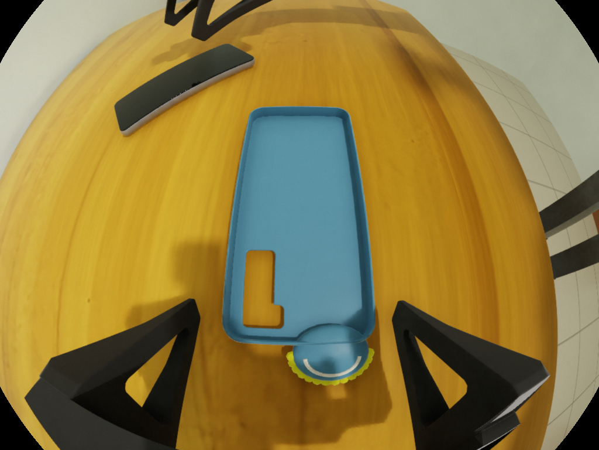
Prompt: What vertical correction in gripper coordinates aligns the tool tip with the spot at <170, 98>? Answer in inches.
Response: It's 4.8 in up in the gripper's frame.

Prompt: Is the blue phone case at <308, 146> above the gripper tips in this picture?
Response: Yes.

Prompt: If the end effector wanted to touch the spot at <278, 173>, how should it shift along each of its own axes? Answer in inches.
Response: The gripper should go 0.5 in left, 2.0 in up and 2.9 in forward.

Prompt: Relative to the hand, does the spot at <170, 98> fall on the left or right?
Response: The spot at <170, 98>? left.

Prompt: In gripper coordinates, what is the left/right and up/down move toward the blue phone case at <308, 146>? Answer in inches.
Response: You'd move 0.3 in right and 2.7 in up.

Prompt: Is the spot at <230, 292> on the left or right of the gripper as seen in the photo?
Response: Left, no doubt.

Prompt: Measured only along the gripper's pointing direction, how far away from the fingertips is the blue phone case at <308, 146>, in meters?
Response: Approx. 0.092 m.

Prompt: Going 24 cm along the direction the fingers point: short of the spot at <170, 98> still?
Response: no

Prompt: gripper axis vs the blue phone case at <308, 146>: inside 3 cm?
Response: no

